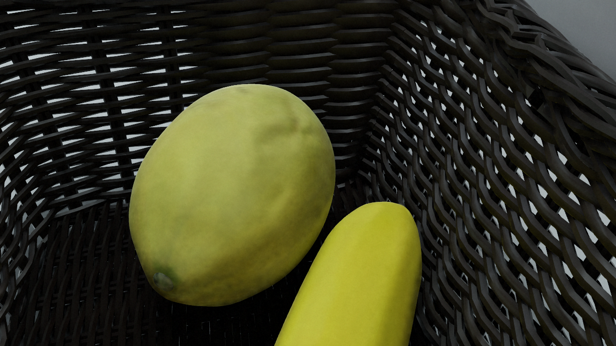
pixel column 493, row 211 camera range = 17.2 centimeters.
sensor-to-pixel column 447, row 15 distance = 21.4 centimeters.
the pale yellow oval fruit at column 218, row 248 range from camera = 17.2 centimeters.
